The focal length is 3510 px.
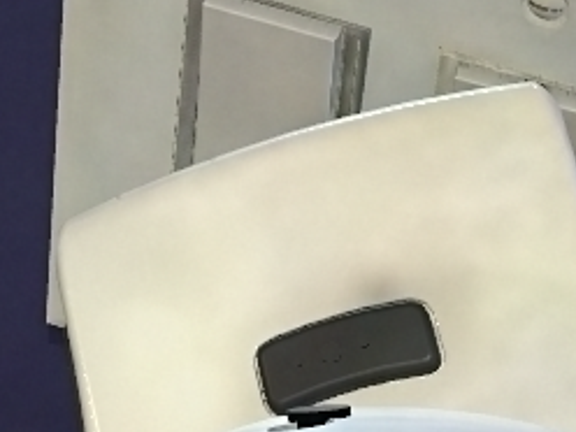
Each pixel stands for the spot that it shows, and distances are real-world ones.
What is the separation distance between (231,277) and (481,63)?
0.197 m

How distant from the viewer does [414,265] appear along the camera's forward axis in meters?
0.408

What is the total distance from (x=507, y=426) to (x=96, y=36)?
344mm

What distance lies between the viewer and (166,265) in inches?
16.31

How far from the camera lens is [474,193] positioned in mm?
410

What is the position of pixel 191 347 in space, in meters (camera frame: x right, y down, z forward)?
(-0.011, 0.015, 0.409)

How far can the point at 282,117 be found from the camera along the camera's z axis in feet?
2.043

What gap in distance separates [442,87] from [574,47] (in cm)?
2.7

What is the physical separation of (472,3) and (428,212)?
189mm

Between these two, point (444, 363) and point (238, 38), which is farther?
point (238, 38)

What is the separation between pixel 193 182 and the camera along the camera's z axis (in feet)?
1.375

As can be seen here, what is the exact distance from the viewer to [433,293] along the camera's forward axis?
0.406 meters

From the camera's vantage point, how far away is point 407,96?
61.3cm

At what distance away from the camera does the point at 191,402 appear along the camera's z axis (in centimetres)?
40.7

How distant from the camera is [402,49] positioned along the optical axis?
60.6 cm

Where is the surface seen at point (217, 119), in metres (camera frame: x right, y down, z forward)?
(-0.013, -0.017, 0.629)

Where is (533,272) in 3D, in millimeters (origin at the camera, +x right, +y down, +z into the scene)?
(28, 7, 405)

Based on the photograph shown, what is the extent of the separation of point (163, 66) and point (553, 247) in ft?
0.752

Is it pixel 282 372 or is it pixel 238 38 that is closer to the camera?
pixel 282 372

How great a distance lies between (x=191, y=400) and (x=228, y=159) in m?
0.032
